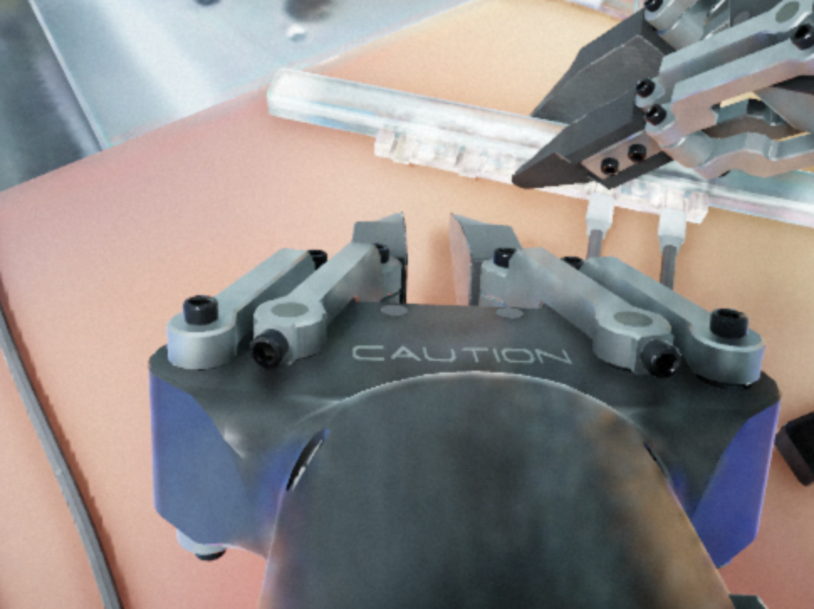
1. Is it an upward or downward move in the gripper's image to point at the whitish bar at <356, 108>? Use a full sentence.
In image space, the end effector points at the whitish bar at <356, 108> after moving up.
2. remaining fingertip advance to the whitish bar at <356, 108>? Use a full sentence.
The forward offset of the whitish bar at <356, 108> from the gripper's fingertips along the gripper's axis is 5.5 cm.
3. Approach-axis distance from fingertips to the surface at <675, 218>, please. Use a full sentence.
The remaining forward travel before the fingers are even with the surface at <675, 218> is 2.7 cm.
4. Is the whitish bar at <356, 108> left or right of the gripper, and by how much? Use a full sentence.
Relative to the jaws, the side-to-side position of the whitish bar at <356, 108> is 2.2 cm to the left.
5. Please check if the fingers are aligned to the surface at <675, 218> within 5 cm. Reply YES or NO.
NO
